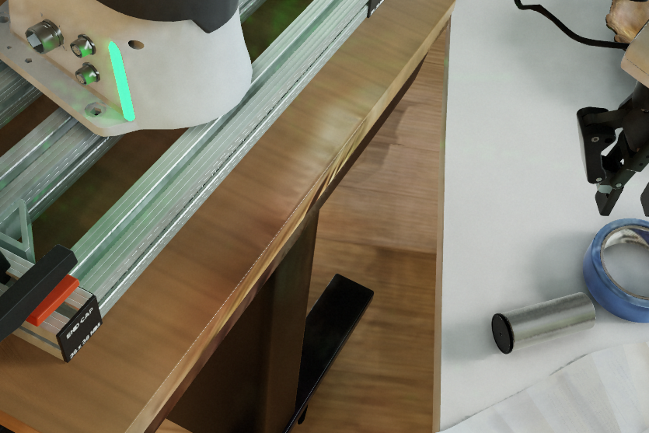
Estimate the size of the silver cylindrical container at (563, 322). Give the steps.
Physical size ≈ 8.7 cm
Edges: (493, 335), (594, 310)
Size in pixels = sqrt((594 - 493)^2 + (335 - 310)^2) = 104 px
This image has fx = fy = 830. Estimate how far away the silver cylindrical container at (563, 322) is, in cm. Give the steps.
Depth = focal length * physical size / size in pixels = 830 * 8.7 / 104 = 69.4 cm
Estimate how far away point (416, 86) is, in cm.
191.7
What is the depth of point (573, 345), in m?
0.708
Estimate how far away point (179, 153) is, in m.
0.682
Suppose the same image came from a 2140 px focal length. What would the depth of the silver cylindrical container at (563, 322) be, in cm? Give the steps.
Depth = focal length * physical size / size in pixels = 2140 * 8.7 / 104 = 179.0 cm
